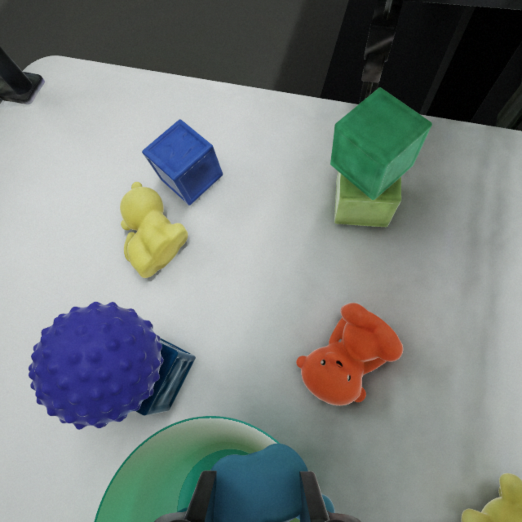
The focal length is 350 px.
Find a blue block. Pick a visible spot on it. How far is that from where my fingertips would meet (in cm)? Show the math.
Where the fingertips would meet: pixel (258, 491), depth ~ 15.2 cm
Blue block: pixel (182, 144), depth ~ 35.5 cm
Ahead = object depth - fingertip depth = 35.5 - 15.2 = 20.3 cm
Right of the fingertips ~ -7.9 cm
Down from the fingertips ~ -22.0 cm
Total distance = sqrt(ahead**2 + right**2 + down**2) = sqrt(20.3**2 + (-7.9)**2 + (-22.0)**2) = 31.0 cm
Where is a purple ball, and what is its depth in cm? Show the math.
Location: (96, 342)
Opposite edges: (91, 303), (100, 428)
Apparent span = sqrt((100 - 91)**2 + (428 - 303)**2) = 125 px
Real span ~ 8.2 cm
Depth = focal length * real span / apparent span = 350 * 8.2 / 125 = 23.0 cm
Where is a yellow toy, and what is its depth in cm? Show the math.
Location: (140, 217)
Opposite edges: (121, 200), (170, 261)
Apparent span = sqrt((170 - 121)**2 + (261 - 200)**2) = 78 px
Real span ~ 8.0 cm
Depth = focal length * real span / apparent span = 350 * 8.0 / 78 = 35.9 cm
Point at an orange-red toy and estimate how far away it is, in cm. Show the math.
Location: (338, 376)
Opposite edges: (316, 396), (381, 319)
Apparent span = sqrt((381 - 316)**2 + (396 - 319)**2) = 101 px
Real span ~ 8.4 cm
Depth = focal length * real span / apparent span = 350 * 8.4 / 101 = 29.1 cm
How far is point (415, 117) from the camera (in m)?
0.272
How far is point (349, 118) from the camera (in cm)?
27.8
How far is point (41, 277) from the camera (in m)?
0.382
